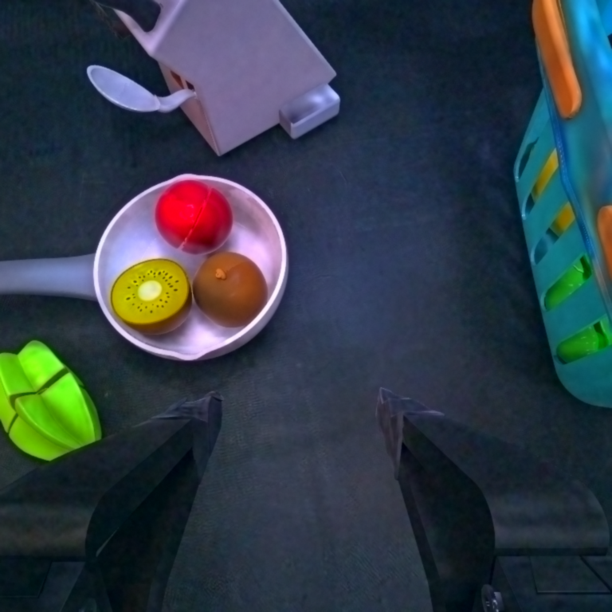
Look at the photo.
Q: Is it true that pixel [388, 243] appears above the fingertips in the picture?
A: Yep.
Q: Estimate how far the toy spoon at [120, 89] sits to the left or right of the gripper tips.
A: Left by 10.2 centimeters.
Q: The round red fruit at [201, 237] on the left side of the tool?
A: Yep.
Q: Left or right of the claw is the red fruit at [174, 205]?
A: Left.
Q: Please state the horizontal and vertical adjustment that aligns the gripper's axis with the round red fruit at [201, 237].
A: Left by 6.0 centimeters, up by 3.2 centimeters.
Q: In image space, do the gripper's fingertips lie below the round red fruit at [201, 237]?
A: Yep.
